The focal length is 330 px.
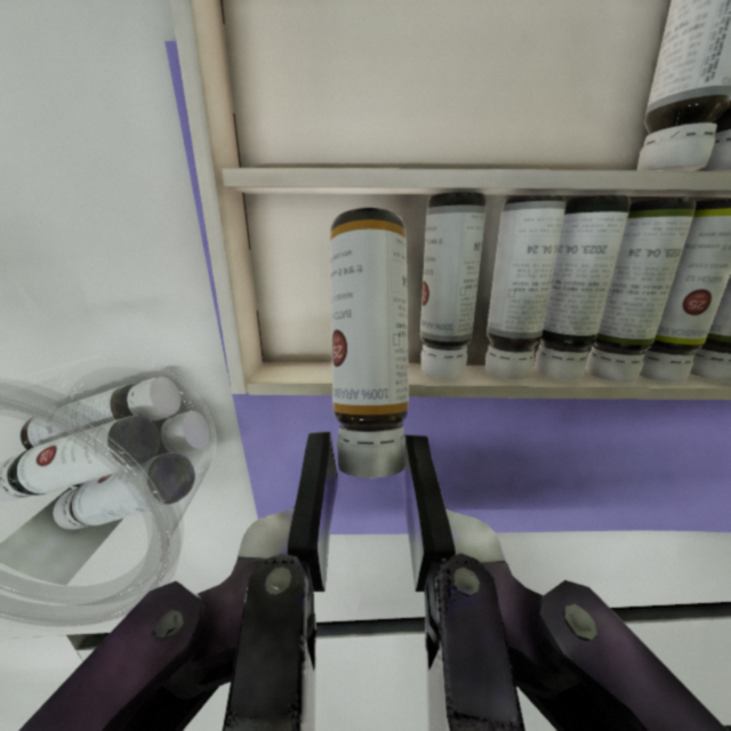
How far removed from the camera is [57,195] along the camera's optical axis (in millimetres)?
151

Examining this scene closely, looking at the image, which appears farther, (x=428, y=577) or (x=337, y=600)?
(x=337, y=600)

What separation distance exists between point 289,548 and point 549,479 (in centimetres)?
18.9

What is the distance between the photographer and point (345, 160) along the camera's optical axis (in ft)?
0.470

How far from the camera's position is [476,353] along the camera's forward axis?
0.174 metres

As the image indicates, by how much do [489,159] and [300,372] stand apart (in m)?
0.129

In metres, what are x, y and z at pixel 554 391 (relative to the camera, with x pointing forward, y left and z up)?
(0.152, -0.088, -0.012)

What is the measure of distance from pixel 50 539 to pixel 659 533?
0.368 meters

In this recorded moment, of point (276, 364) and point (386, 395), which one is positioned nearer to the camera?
point (386, 395)

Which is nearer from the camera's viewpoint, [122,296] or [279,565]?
[279,565]

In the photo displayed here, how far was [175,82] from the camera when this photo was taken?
13.4 cm

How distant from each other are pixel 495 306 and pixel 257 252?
0.374 ft

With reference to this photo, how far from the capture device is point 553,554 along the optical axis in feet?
0.750

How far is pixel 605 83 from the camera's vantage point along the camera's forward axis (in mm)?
133

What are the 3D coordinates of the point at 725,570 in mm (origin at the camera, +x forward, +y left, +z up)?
(233, -258, -147)

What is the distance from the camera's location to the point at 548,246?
13.2 centimetres

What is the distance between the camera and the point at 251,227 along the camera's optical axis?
0.497ft
